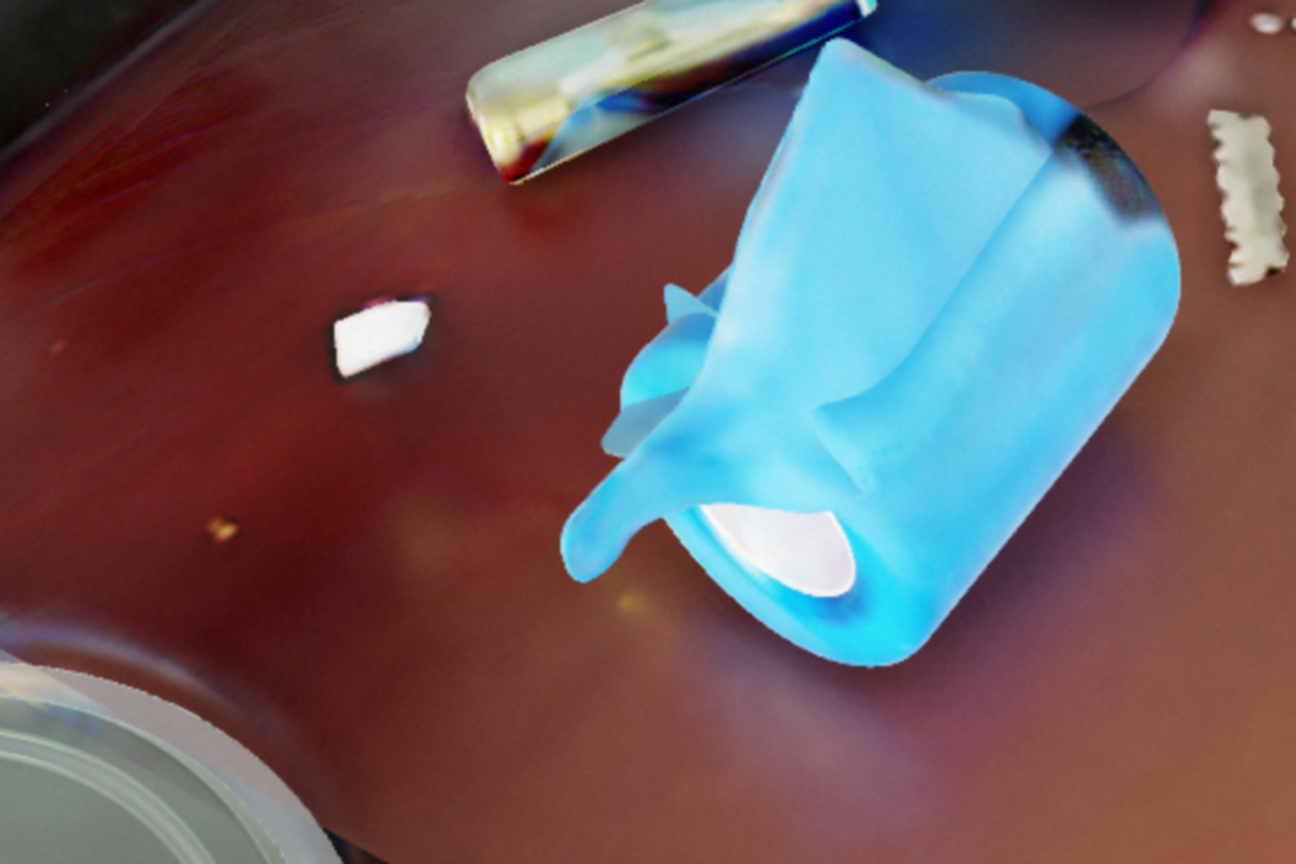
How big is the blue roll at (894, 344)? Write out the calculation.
Actual size ≈ 7.5 cm
Edges: (731, 595), (1056, 97)
Apparent size = √((1056 − 731)² + (595 − 97)²) = 595 px
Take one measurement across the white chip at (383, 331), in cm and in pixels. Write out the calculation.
Actual size ≈ 1.5 cm
Edges: (337, 351), (428, 314)
Apparent size = √((428 − 337)² + (351 − 314)²) = 98 px
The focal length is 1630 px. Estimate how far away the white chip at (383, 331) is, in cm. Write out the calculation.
Depth = focal length × actual size / apparent size = 1630 × 1.5 / 98 = 24.9 cm
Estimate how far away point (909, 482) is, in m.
0.18
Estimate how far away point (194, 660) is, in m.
0.22
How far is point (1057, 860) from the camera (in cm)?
19.0
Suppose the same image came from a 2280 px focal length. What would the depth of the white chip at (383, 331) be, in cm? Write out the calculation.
Depth = focal length × actual size / apparent size = 2280 × 1.5 / 98 = 34.9 cm
